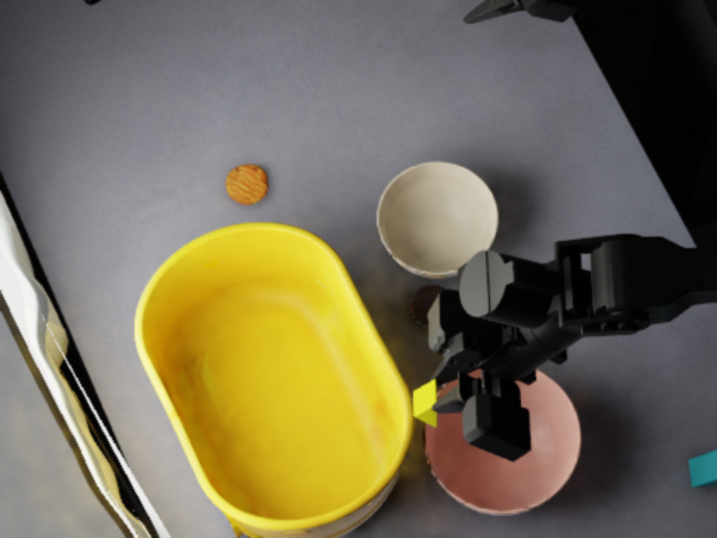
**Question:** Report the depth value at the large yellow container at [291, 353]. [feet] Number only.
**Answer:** 8.5

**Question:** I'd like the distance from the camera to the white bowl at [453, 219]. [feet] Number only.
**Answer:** 8.6

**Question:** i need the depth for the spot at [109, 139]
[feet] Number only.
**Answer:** 8.8

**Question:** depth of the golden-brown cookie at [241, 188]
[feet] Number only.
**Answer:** 8.7

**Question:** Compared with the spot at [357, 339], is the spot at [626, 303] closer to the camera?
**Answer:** yes

